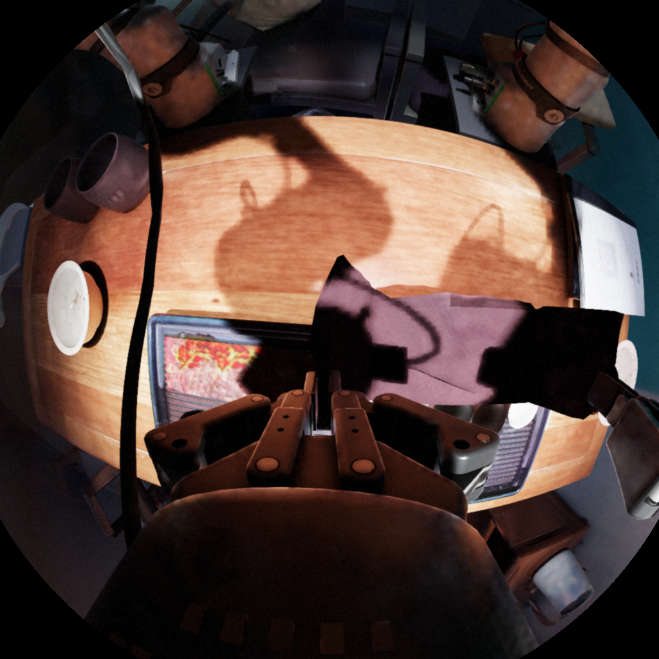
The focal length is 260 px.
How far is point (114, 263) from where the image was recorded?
1.156 ft

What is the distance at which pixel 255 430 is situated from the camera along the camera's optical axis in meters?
0.108

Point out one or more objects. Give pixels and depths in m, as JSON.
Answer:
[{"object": "white rectangular document", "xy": [603, 232], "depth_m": 0.281}, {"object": "dark rounded container", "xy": [113, 174], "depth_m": 0.248}, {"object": "round bowl", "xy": [76, 317], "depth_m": 0.355}]

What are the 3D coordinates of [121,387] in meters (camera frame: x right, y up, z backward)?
(-0.389, -0.109, -0.373)

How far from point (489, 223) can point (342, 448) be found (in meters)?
0.399

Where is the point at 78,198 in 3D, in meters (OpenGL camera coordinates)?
(-0.461, 0.241, -0.278)

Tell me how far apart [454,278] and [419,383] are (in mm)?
207

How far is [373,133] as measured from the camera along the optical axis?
0.318m

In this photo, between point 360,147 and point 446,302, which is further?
point 360,147

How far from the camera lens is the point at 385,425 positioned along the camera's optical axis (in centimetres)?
10.7

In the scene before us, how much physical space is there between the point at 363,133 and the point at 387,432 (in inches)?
15.88

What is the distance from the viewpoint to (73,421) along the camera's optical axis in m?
0.394

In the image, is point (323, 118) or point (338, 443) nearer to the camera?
point (338, 443)

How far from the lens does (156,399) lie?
311 mm

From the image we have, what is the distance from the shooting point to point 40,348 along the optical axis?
0.383m

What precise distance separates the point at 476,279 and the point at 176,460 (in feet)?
1.280

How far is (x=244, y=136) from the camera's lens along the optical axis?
0.325 m

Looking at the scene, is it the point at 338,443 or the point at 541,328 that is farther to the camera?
the point at 541,328
